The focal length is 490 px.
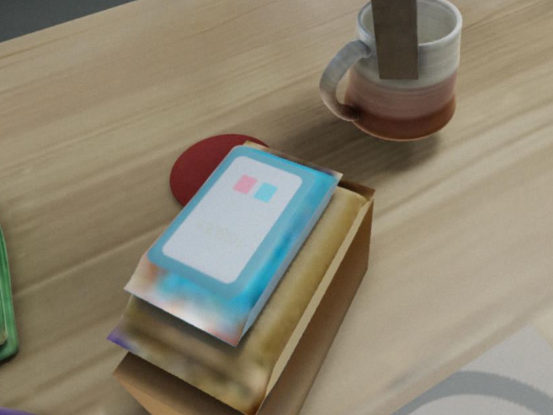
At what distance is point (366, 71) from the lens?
353 mm

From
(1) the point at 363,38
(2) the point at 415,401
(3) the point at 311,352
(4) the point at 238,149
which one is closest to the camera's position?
(4) the point at 238,149

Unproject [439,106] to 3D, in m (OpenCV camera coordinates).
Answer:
(0.124, -0.077, 0.363)

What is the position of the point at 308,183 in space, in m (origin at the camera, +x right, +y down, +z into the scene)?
(0.015, -0.011, 0.223)

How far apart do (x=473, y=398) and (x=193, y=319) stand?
0.608 feet

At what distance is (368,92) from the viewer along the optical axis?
36.2 cm

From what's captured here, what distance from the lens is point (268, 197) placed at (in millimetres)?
219

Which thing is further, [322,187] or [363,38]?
[363,38]

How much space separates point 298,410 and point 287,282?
110 millimetres

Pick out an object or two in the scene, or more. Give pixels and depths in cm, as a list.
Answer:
- small blue packet [264, 193]: 22.1 cm

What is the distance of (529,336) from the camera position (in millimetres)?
304

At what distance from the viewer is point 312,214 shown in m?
0.220

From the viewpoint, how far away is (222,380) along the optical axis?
8.27 inches

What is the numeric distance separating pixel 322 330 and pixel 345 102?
202 mm

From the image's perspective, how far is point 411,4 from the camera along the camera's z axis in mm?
286

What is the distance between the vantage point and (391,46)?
0.314 metres

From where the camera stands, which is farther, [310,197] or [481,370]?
[481,370]

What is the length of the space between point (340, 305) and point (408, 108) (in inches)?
6.17
